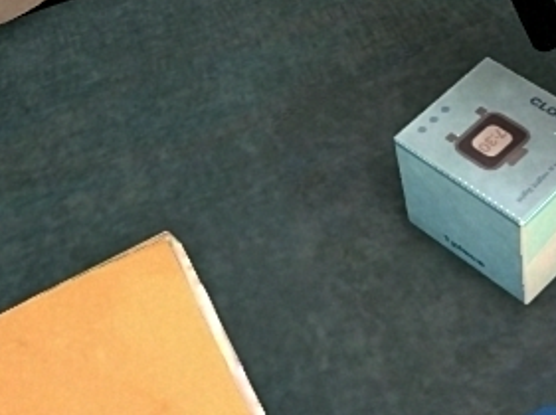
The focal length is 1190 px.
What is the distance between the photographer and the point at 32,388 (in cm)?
60.7

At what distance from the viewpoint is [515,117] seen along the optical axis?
0.572 metres

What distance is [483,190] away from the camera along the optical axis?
1.801 feet

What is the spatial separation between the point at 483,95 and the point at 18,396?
275 mm

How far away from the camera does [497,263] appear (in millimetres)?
582

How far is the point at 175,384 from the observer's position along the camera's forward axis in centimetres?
59.2

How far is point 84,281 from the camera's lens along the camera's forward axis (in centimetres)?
64.1

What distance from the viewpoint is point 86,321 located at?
62.5cm

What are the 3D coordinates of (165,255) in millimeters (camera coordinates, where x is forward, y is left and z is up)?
(641, 60, -25)

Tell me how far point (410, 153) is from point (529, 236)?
0.071 m

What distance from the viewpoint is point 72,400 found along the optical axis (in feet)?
1.964

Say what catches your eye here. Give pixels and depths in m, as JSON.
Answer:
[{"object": "light blue box", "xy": [517, 222], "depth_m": 0.536}]

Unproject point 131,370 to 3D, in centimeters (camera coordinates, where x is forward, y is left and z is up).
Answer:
(60.2, 7.2, -8.0)
